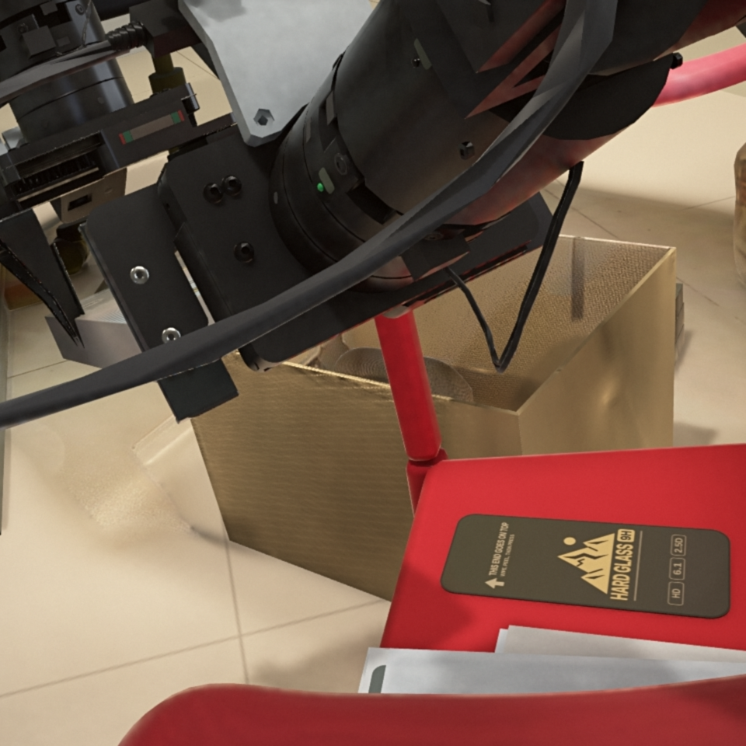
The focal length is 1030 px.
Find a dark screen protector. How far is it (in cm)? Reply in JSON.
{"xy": [608, 553], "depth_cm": 56.4}
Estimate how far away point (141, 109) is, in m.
0.487
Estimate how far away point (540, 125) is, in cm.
11.8
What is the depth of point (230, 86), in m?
0.289
